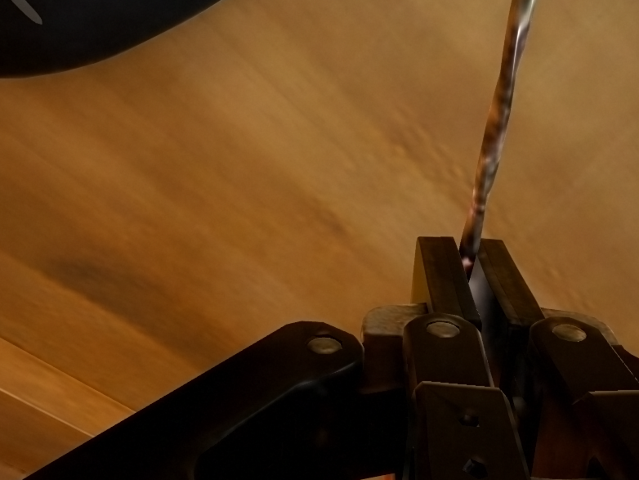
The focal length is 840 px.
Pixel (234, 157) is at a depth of 24cm.
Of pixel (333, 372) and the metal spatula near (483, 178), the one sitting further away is the metal spatula near (483, 178).
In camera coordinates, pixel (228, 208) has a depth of 25cm.
